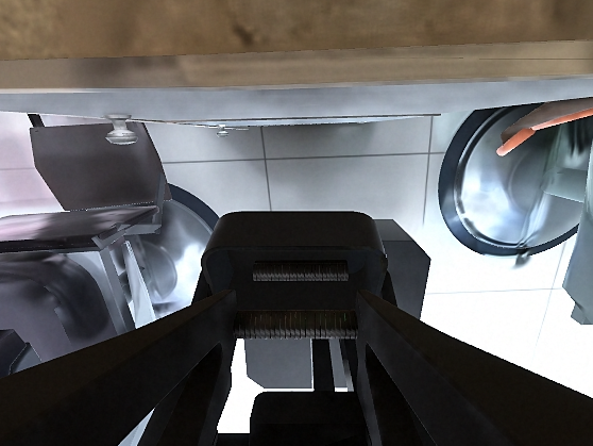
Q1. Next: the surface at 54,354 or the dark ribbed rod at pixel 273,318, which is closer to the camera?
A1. the dark ribbed rod at pixel 273,318

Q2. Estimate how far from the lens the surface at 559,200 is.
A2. 875 mm

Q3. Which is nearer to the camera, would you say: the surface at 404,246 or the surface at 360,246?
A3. the surface at 360,246

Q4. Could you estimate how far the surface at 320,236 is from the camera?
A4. 79 mm

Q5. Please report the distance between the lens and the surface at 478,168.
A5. 893 mm

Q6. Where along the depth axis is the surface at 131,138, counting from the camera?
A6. 225 mm

